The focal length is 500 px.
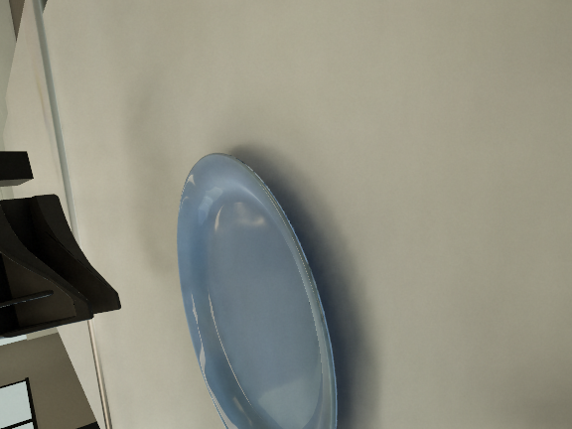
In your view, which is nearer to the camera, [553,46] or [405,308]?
[553,46]

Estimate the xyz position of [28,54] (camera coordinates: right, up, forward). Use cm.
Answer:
(-49.8, 31.0, 96.4)

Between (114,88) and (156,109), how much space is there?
12.5 centimetres

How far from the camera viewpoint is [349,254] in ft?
0.635

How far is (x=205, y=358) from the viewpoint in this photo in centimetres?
32.7

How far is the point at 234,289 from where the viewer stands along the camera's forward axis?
0.951 feet

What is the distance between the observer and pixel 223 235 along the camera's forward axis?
11.45 inches

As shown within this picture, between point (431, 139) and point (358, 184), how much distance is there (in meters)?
0.038

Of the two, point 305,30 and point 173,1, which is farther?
point 173,1

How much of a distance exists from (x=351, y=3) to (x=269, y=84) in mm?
63

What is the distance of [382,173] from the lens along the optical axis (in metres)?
0.169

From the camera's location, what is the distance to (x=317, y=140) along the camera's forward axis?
0.653 feet

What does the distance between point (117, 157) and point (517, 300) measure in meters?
0.446

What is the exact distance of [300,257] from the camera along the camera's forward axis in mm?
195

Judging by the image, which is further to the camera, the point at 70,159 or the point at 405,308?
the point at 70,159

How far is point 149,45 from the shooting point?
1.178ft

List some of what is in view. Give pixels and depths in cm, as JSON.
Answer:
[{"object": "blue plate", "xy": [272, 325], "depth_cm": 25.5}]

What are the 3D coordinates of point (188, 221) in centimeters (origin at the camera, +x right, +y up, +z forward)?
(-6.1, -0.5, 31.2)
